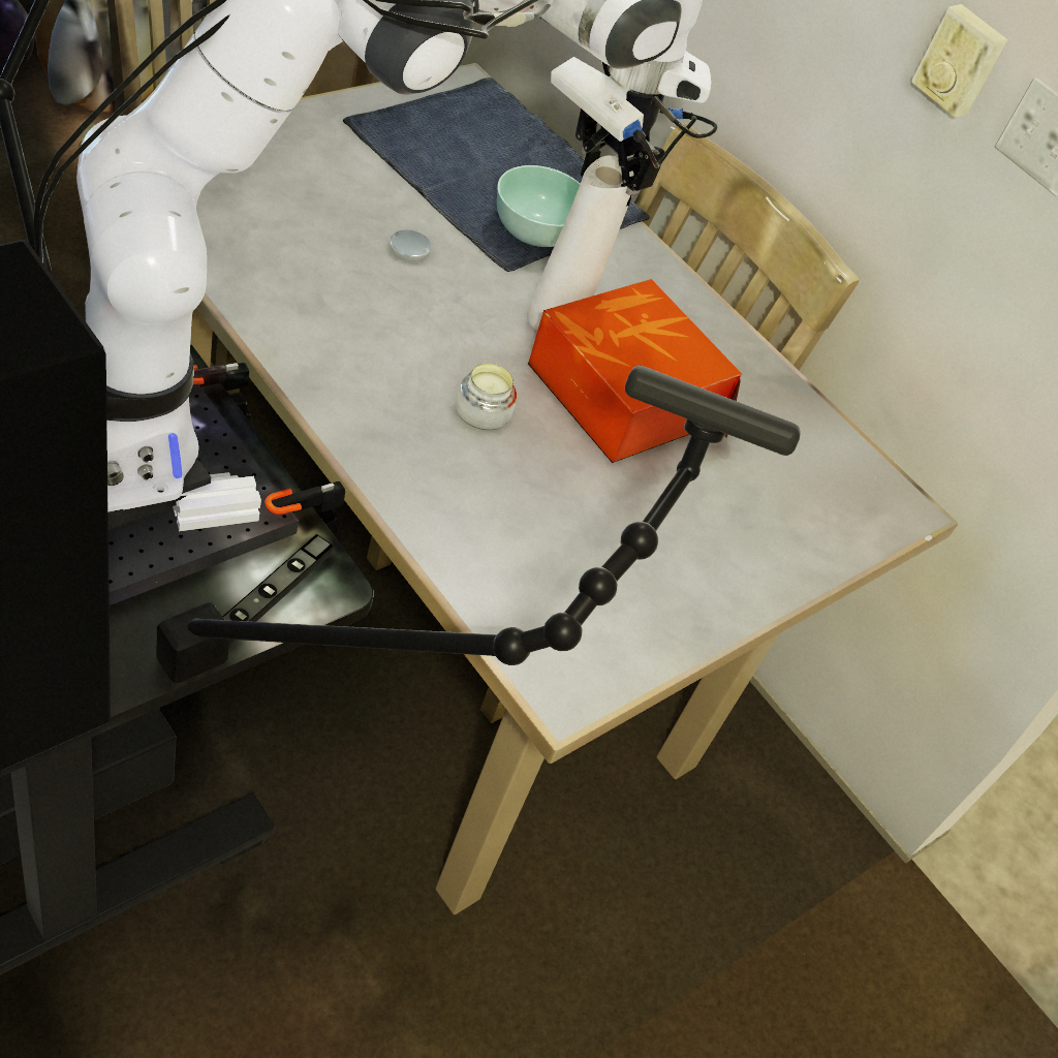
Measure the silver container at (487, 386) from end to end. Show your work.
True span ~ 9.1 cm
Edge pixels: (477, 428), (496, 364)
Span in the image = sqrt((496 - 477)**2 + (428 - 364)**2) = 67 px
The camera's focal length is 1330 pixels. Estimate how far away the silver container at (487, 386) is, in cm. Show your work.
Depth = focal length * true span / span in the image = 1330 * 9.1 / 67 = 180.6 cm
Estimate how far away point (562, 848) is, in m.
2.282
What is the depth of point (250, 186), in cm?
203.5
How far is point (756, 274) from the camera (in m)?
2.132
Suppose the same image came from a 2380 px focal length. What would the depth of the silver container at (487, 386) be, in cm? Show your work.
Depth = focal length * true span / span in the image = 2380 * 9.1 / 67 = 323.3 cm
